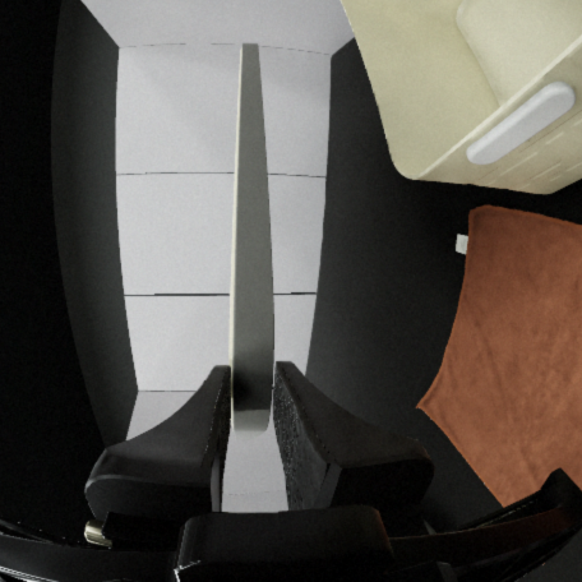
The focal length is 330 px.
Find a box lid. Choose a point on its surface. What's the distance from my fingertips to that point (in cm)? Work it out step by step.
Where the fingertips would meet: pixel (252, 383), depth ≈ 11.9 cm
Box lid: pixel (258, 349), depth ≈ 11.6 cm
Ahead = object depth - fingertip depth = 11.6 - 11.9 = -0.3 cm
Right of the fingertips ≈ 0.2 cm
Down from the fingertips ≈ -1.4 cm
Total distance = sqrt(ahead^2 + right^2 + down^2) = sqrt((-0.3)^2 + 0.2^2 + (-1.4)^2) = 1.4 cm
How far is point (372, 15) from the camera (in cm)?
29.6
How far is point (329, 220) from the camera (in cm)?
96.1
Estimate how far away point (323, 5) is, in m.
0.54
